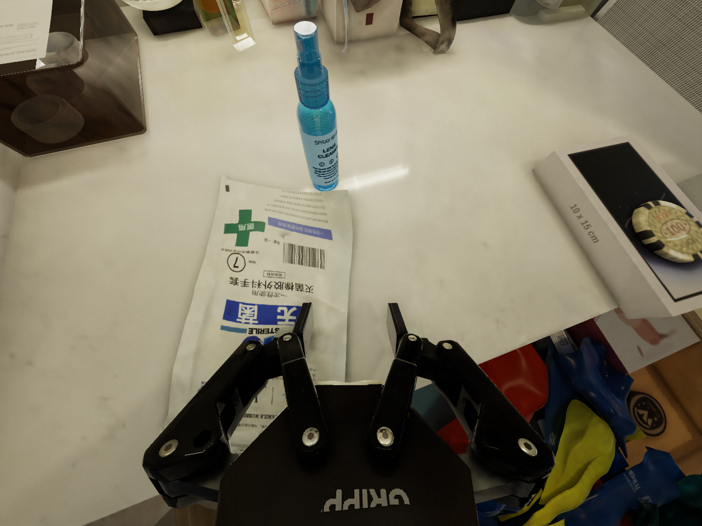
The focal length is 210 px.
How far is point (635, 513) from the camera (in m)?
0.270
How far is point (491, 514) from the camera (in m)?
0.217
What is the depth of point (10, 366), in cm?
17.2
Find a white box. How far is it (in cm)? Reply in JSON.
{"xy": [641, 288], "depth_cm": 18.3}
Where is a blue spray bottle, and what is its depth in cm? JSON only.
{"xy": [320, 141], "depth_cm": 16.9}
